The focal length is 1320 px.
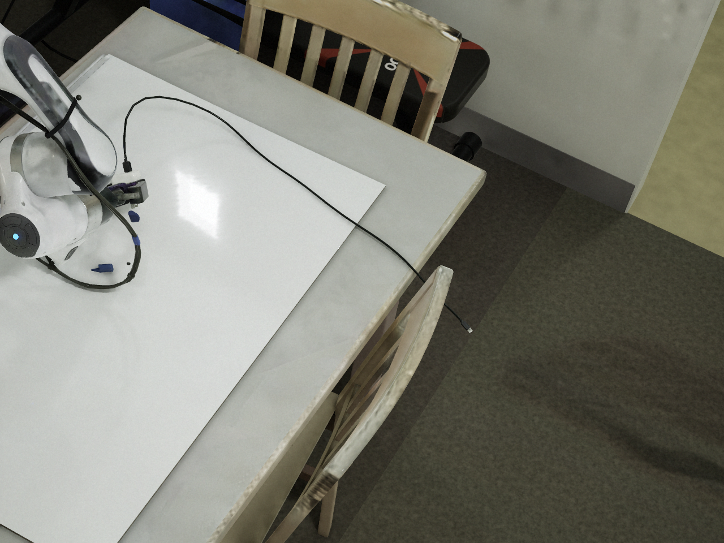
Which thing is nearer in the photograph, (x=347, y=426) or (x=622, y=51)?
(x=347, y=426)

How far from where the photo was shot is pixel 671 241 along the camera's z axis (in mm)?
3412

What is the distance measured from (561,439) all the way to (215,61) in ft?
3.80

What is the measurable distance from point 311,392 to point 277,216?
363 millimetres

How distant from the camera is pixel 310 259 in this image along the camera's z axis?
2.21 metres

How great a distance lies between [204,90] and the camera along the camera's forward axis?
2446mm

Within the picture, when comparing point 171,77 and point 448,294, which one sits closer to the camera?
point 171,77

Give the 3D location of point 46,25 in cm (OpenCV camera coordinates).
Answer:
(-85.4, -66.6, 357.3)

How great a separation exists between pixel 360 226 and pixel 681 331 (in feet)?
4.13

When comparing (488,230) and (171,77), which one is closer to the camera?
(171,77)

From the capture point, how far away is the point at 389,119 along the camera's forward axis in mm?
2565

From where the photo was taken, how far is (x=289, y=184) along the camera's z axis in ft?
7.58

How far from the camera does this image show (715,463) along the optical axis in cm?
297.7

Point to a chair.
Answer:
[405, 41]

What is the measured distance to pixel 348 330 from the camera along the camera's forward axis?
2125 mm

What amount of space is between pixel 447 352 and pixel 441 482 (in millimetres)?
354

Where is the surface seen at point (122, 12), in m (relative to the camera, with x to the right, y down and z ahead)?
(-0.676, -0.732, 3.722)

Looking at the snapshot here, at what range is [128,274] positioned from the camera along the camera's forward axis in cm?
204.1
